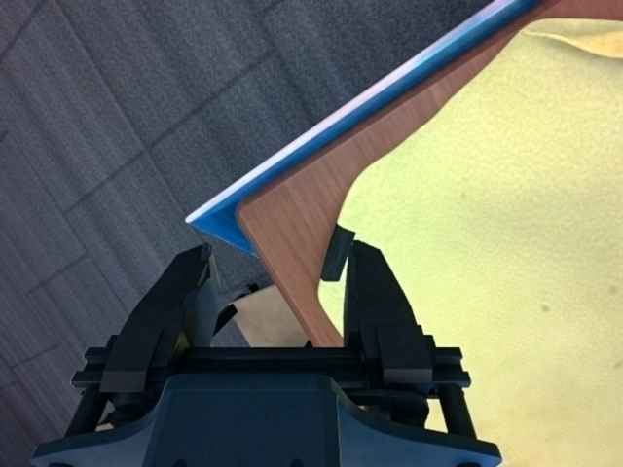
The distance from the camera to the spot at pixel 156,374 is 8.9 centimeters.
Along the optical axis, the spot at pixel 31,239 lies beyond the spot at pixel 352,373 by 137.2 centimeters.
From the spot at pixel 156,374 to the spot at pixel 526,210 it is 22.6 centimeters.
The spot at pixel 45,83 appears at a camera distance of 117.8 centimeters.
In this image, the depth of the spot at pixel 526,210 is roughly 23.1 centimeters.
